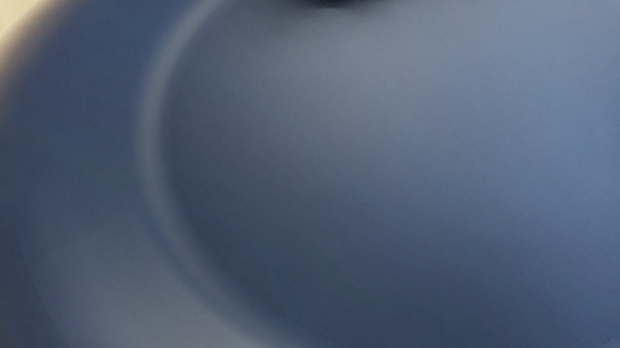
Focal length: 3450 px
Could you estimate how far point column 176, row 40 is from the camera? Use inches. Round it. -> 20 inches.
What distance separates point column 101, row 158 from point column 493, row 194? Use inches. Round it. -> 2 inches.
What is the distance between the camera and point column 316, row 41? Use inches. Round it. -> 20 inches.
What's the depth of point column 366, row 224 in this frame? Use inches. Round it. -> 19 inches.
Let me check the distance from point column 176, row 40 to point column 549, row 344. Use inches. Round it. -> 3 inches.
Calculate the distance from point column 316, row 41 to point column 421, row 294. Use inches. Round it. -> 2 inches.
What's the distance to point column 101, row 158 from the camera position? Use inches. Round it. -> 19 inches.
